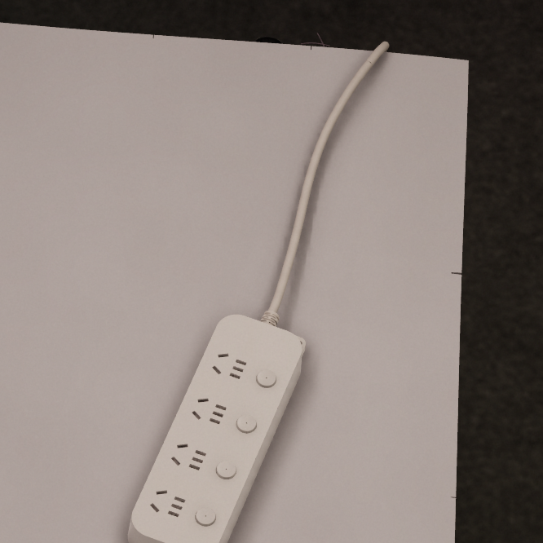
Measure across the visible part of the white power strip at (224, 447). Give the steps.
Real size ≈ 7.2 cm
Opposite edges: (171, 424), (261, 464)
Size in pixels = √((261 − 171)² + (464 − 424)²) = 98 px
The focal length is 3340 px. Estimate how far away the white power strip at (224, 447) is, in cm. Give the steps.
Distance from the camera = focal length × real size ÷ size in pixels = 3340 × 7.2 ÷ 98 = 245.4 cm
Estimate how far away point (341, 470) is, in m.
2.46
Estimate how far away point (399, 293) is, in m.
2.54
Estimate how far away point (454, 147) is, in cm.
261.0
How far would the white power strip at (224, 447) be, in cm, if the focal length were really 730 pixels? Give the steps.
Distance from the camera = focal length × real size ÷ size in pixels = 730 × 7.2 ÷ 98 = 53.6 cm
